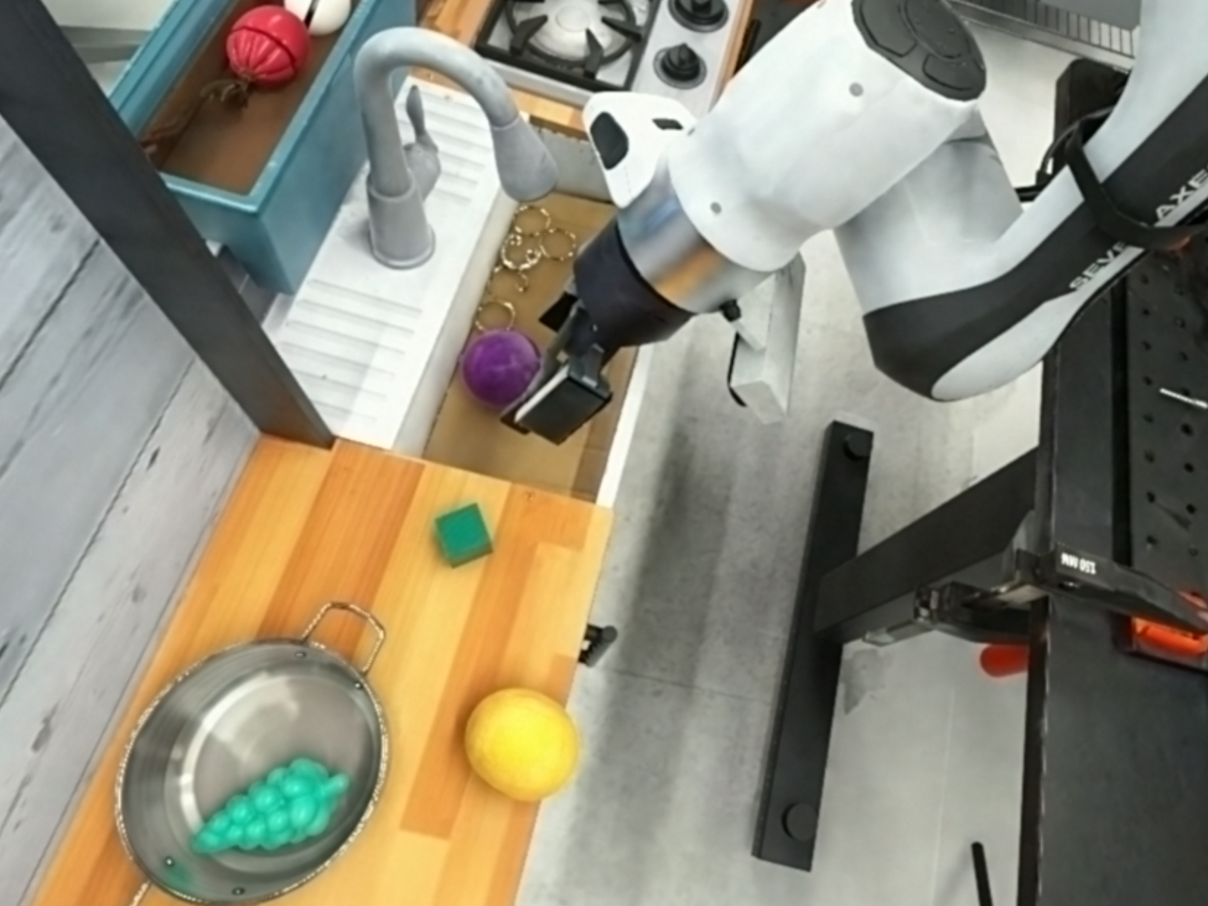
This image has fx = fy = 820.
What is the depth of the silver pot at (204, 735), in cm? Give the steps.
Actual size ≈ 13.6 cm
Opposite edges: (182, 673), (315, 876)
Apparent size = sqrt((315 - 182)^2 + (876 - 673)^2) = 243 px
Distance from the camera = focal length * actual size / apparent size = 820 * 13.6 / 243 = 45.9 cm
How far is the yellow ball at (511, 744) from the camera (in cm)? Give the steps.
Actual size ≈ 6.4 cm
Opposite edges: (466, 744), (578, 744)
Apparent size = 578 - 466 = 112 px
Distance from the camera = focal length * actual size / apparent size = 820 * 6.4 / 112 = 46.9 cm
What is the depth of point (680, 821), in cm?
103.9
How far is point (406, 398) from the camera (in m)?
0.590
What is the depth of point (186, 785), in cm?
47.1
